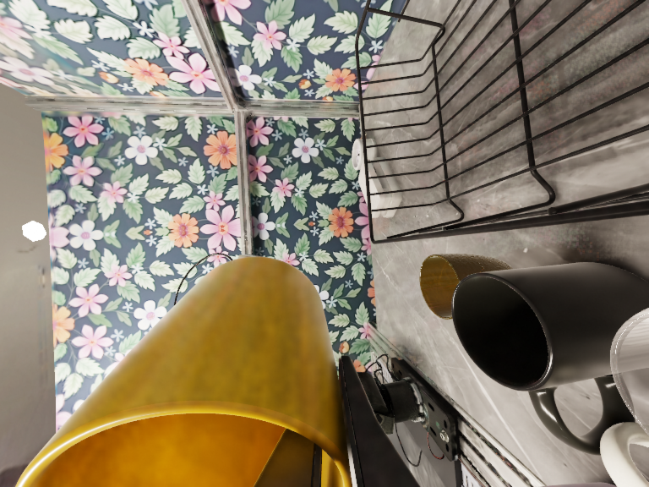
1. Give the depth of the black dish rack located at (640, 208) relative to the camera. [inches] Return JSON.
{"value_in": 3.1}
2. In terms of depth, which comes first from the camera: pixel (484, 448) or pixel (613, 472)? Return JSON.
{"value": "pixel (613, 472)"}
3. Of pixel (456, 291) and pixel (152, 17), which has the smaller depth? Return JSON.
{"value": "pixel (456, 291)"}
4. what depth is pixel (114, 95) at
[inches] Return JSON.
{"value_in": 24.8}
